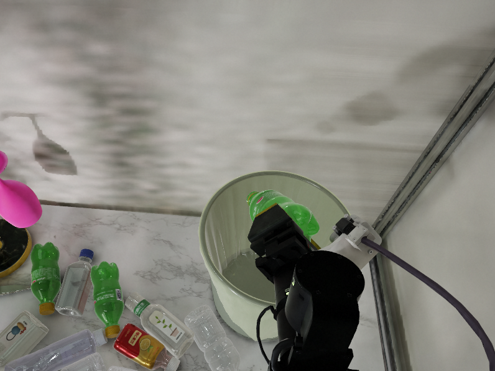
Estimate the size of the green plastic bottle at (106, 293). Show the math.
Real size ≈ 14.6 cm
Opposite edges: (103, 261), (111, 327)
Apparent size = √((111 - 103)² + (327 - 261)²) = 66 px
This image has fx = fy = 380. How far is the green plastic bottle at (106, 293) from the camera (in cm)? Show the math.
Distance from the camera = focal length × real size / apparent size = 380 × 14.6 / 66 = 84.1 cm
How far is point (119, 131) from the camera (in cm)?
76.2
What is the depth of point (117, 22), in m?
0.567
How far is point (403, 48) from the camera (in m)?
0.563
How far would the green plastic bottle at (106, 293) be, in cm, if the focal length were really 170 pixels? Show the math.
Distance from the camera = focal length × real size / apparent size = 170 × 14.6 / 66 = 37.6 cm
